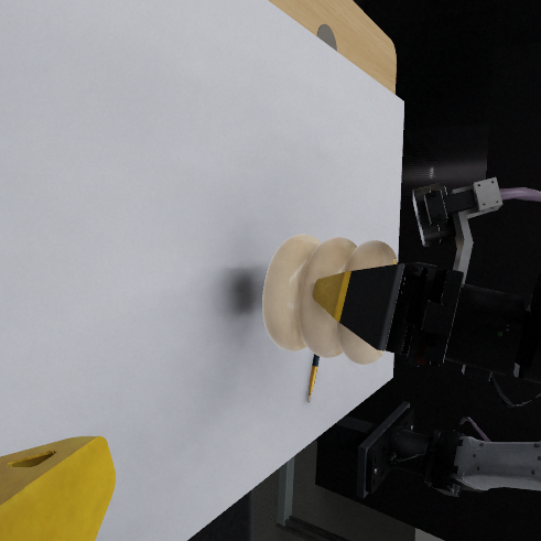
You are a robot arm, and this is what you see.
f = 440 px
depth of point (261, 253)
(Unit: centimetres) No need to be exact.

46 cm

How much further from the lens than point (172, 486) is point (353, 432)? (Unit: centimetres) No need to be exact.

39 cm

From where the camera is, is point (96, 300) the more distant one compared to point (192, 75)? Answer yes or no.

No

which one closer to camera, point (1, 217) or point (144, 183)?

Point (1, 217)

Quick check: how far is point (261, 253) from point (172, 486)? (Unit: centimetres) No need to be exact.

22 cm

